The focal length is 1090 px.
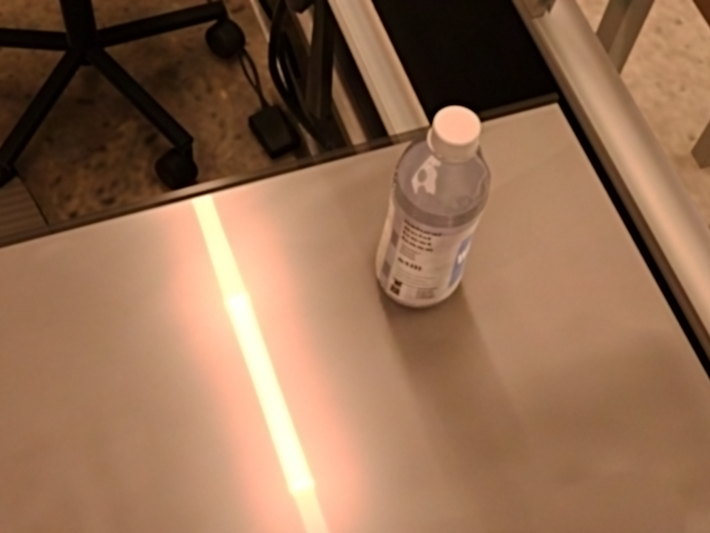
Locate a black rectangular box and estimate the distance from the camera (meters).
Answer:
(264,126), 1.875 meters

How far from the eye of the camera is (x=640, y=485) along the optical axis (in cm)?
79.1

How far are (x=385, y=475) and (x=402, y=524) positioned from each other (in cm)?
3.7

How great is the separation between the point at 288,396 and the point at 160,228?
0.173m

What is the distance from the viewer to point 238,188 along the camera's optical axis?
883mm

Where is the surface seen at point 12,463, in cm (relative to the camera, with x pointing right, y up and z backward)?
(-23.9, -13.7, -76.1)

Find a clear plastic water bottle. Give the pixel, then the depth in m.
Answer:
[416,277], 0.796 m

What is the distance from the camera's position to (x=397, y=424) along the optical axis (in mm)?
798

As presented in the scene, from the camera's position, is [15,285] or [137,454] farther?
[15,285]

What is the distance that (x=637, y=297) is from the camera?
86.5cm

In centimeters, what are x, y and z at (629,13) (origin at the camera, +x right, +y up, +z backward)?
(35.6, 32.8, -142.7)

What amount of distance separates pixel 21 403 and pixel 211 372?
13.7 centimetres

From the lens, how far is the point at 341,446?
786 millimetres

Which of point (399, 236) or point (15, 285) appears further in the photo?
point (15, 285)

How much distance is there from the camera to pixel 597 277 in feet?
2.857

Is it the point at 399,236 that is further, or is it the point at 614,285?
the point at 614,285

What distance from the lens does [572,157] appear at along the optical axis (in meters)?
0.924

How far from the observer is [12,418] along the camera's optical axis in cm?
77.6

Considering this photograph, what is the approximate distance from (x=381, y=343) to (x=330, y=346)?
39 mm
